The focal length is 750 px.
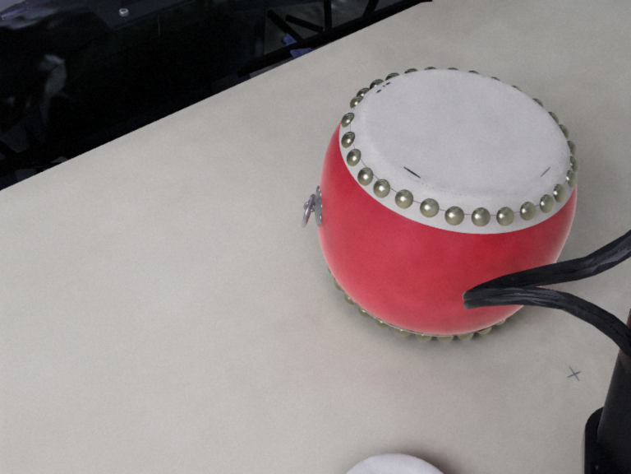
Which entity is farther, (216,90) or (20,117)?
(216,90)

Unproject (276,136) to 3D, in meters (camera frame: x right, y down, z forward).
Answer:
(-0.028, -0.071, 0.531)

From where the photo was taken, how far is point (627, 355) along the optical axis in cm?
25.8

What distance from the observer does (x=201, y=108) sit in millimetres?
546

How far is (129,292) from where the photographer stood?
0.426 m

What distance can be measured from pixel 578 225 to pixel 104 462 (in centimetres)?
32.7

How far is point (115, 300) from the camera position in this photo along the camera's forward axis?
421 mm

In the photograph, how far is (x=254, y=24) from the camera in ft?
2.148

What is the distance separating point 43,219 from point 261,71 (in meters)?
1.467

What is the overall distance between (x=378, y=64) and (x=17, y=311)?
0.339 metres

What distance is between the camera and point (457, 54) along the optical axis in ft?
2.046

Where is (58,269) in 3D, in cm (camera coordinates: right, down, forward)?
(-14.8, 1.9, 43.3)

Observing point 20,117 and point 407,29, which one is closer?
point 20,117

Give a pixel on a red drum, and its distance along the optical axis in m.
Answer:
(466,167), 0.358 m

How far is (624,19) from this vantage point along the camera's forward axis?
68.8cm

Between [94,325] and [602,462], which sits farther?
[94,325]

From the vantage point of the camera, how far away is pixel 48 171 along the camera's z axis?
48.7 cm

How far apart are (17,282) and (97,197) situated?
0.255ft
